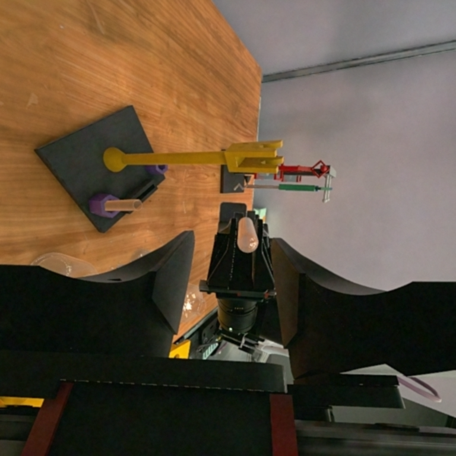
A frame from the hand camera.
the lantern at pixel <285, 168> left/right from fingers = 0.098 meters to the right.
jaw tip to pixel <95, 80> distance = 0.292 meters.
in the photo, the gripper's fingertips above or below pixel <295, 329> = Above.
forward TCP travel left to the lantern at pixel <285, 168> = 0.275 meters.
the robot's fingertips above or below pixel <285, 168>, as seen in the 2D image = Below.
